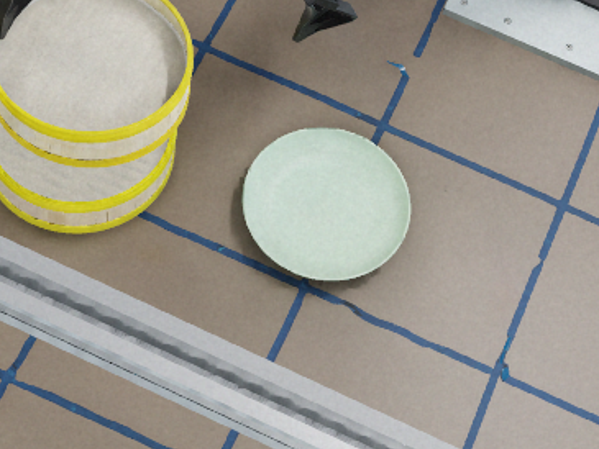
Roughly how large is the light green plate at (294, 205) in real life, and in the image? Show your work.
Real size ≈ 19.7 cm
Edge pixels: (242, 204), (409, 204)
Size in the image = 409 - 242 = 167 px
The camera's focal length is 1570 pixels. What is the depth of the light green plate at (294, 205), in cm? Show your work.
Depth = focal length * real size / size in the image = 1570 * 19.7 / 167 = 185.2 cm
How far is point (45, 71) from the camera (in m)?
1.70
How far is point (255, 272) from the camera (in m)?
1.80
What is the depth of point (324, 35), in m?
1.97
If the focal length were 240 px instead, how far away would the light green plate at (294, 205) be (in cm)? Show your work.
Depth = focal length * real size / size in the image = 240 * 19.7 / 167 = 28.3 cm
